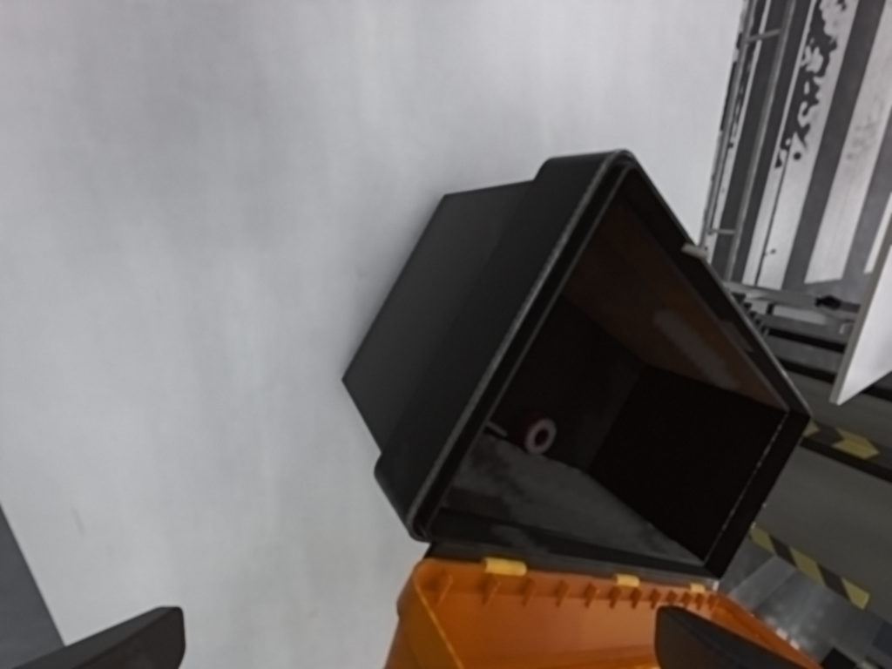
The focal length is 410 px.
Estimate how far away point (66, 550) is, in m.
0.232
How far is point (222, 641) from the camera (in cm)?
29.8
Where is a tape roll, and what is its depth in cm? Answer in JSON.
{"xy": [542, 434], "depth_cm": 39.4}
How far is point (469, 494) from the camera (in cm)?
21.2
